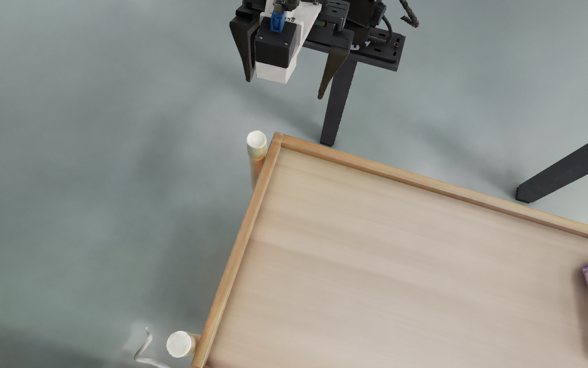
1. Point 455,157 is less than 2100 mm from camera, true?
yes
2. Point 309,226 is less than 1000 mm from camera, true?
yes
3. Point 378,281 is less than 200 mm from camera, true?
no
